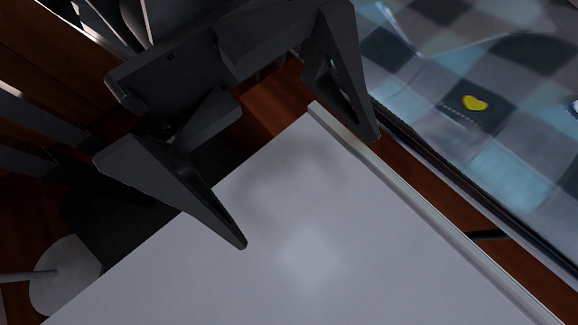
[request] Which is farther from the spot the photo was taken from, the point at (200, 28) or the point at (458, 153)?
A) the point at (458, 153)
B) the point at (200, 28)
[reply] A) the point at (458, 153)
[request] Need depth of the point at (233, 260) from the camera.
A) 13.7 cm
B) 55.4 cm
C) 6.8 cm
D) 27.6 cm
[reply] D) 27.6 cm
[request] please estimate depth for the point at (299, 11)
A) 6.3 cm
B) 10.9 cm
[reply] B) 10.9 cm
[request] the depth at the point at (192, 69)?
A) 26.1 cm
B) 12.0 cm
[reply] B) 12.0 cm
